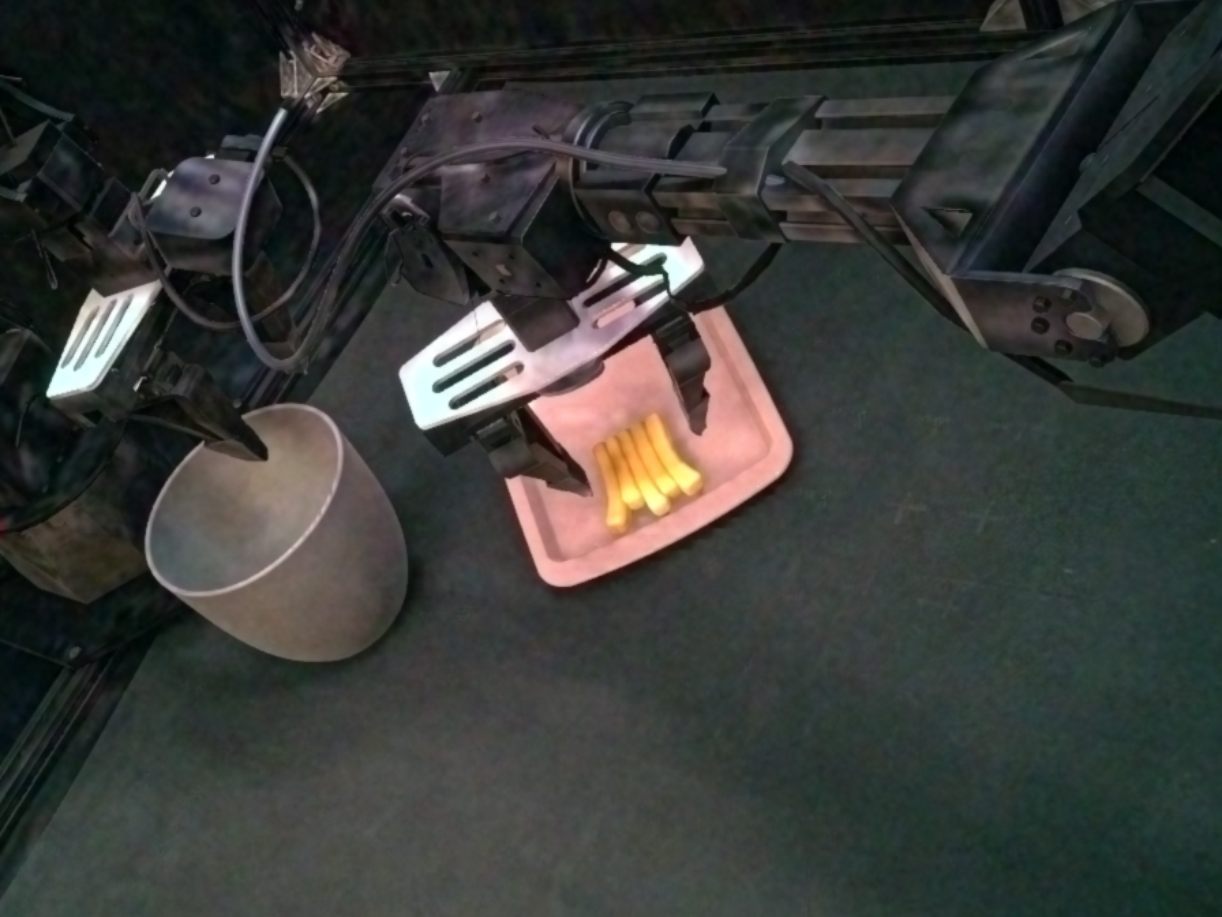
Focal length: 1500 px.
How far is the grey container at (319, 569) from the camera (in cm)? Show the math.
True size ≈ 14.7 cm
Edges: (193, 449), (380, 635)
Size in the image = √((380 - 193)² + (635 - 449)²) = 264 px
Depth = focal length × true size / size in the image = 1500 × 14.7 / 264 = 83.5 cm
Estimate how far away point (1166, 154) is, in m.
0.306
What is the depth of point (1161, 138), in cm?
30.6
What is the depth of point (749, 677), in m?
0.705
